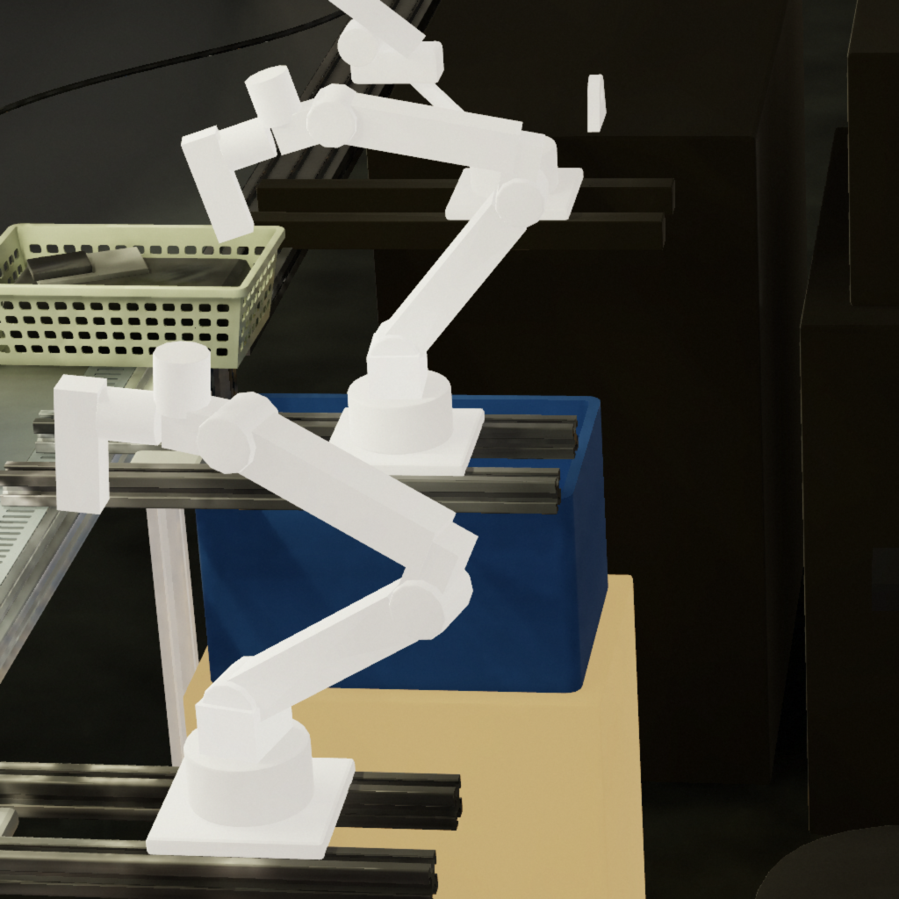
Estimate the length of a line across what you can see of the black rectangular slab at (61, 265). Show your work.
Physical size ≈ 5.6 cm
Edges: (29, 270), (89, 261)
Size in pixels = √((89 - 29)² + (270 - 261)²) = 61 px
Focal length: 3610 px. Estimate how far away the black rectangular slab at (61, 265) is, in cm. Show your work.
Depth = focal length · physical size / size in pixels = 3610 · 5.6 / 61 = 331.4 cm
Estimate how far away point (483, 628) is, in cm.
320.1
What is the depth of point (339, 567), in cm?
319.9
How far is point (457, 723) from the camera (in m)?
3.222
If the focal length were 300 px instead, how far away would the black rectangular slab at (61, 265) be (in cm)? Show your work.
Depth = focal length · physical size / size in pixels = 300 · 5.6 / 61 = 27.5 cm
